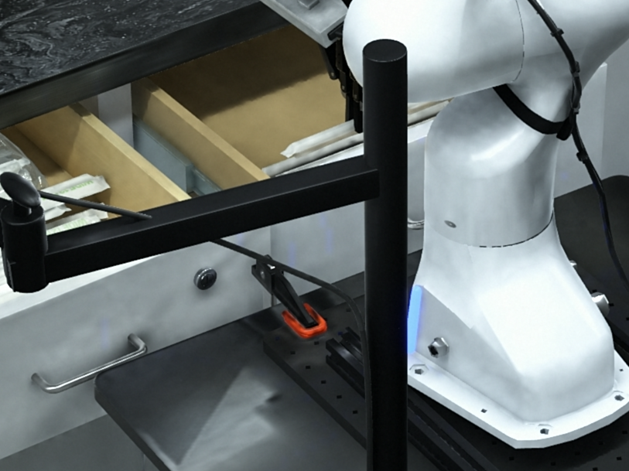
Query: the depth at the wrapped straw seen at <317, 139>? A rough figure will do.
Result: About 3.0 m from the camera.
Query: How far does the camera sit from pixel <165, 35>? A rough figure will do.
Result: The depth is 3.0 m.
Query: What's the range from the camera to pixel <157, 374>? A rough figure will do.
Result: That's 2.7 m.
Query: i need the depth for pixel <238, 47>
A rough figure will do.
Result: The camera is 3.2 m from pixel <238, 47>.
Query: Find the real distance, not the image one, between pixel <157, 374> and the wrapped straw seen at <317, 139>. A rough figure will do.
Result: My estimate is 0.4 m.
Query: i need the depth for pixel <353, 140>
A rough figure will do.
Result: Estimated at 3.1 m.
